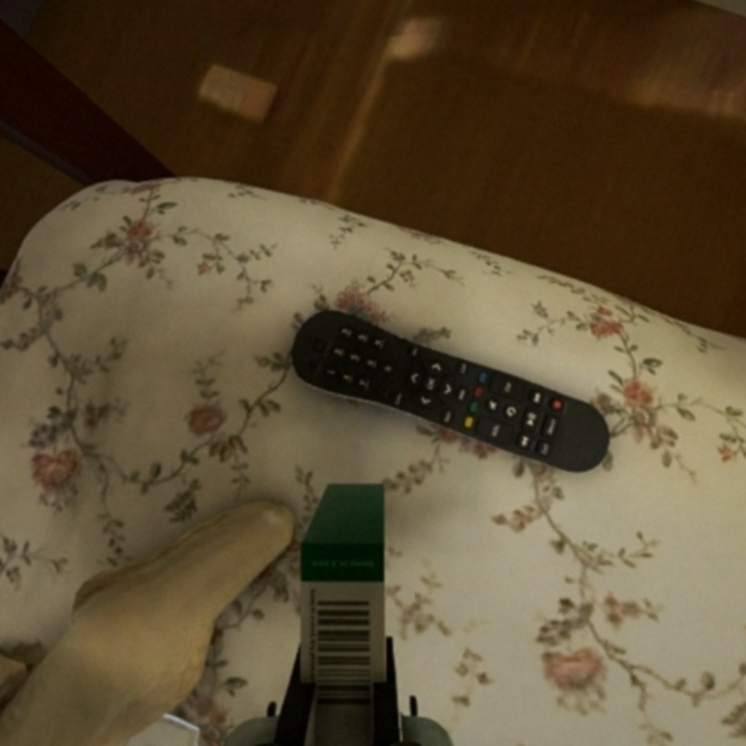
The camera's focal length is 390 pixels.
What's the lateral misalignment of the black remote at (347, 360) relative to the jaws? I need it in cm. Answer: left by 0.8 centimeters
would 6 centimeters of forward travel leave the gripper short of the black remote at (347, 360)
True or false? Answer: true
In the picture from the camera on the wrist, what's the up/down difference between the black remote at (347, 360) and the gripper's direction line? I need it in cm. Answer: up by 9.9 centimeters
